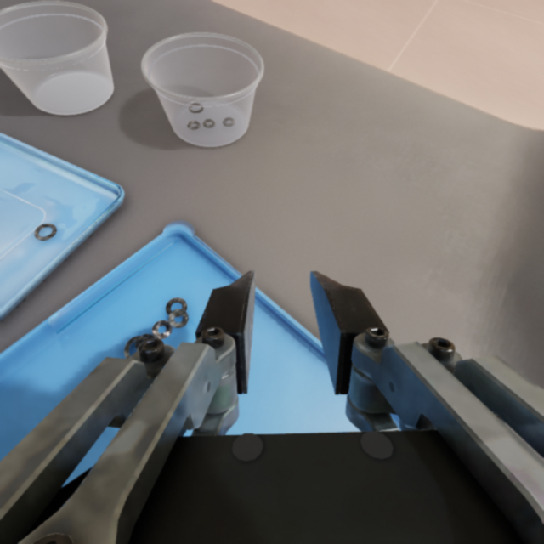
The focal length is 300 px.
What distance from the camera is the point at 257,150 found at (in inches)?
13.22

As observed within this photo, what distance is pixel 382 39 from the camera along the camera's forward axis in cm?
82.8

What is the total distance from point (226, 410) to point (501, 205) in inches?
14.54

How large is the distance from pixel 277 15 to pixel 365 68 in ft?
2.014

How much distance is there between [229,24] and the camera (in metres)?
0.469

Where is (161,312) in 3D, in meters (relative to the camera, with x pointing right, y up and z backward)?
(-0.086, -0.031, -0.235)

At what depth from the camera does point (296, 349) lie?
22.8cm

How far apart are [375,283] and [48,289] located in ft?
0.884

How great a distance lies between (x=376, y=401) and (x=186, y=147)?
33.0 centimetres

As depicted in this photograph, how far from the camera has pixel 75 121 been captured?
1.108 ft

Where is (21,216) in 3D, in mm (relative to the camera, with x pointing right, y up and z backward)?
(-223, 50, -269)

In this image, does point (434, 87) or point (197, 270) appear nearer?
point (197, 270)

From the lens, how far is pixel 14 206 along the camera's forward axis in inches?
10.80

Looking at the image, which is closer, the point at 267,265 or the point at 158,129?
the point at 267,265

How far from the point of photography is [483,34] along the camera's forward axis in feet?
2.902

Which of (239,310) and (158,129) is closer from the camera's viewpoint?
(239,310)

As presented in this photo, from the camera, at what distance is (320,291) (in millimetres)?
109
